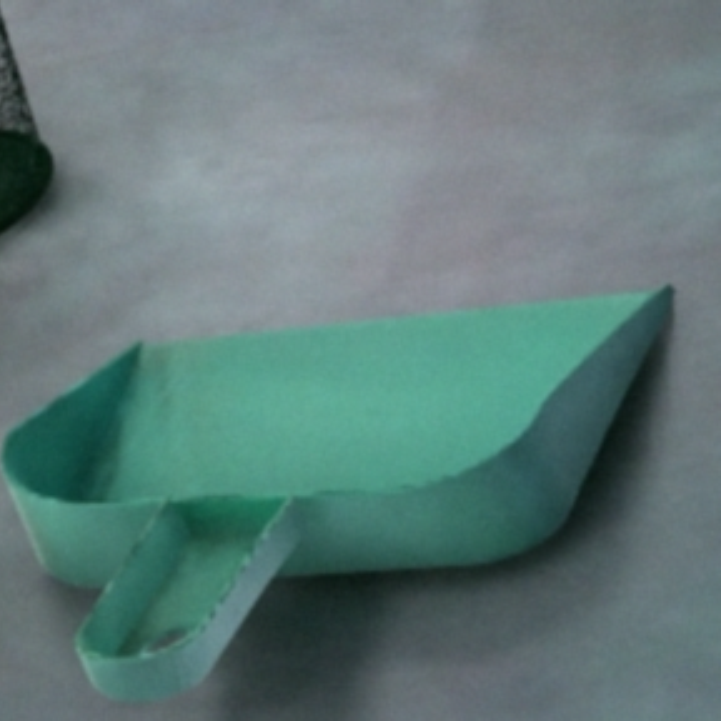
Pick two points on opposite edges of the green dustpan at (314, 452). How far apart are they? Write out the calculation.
Actual span ≈ 16.5 cm
Edge pixels: (42, 564), (668, 307)
Apparent span = sqrt((668 - 42)^2 + (564 - 307)^2) = 677 px
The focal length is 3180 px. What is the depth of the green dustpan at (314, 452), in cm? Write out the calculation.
Depth = focal length * actual span / apparent span = 3180 * 16.5 / 677 = 77.5 cm
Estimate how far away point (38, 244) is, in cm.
91.3
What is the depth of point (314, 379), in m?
0.798
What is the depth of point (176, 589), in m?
0.688
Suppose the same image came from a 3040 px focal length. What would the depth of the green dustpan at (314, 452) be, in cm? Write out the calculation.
Depth = focal length * actual span / apparent span = 3040 * 16.5 / 677 = 74.1 cm
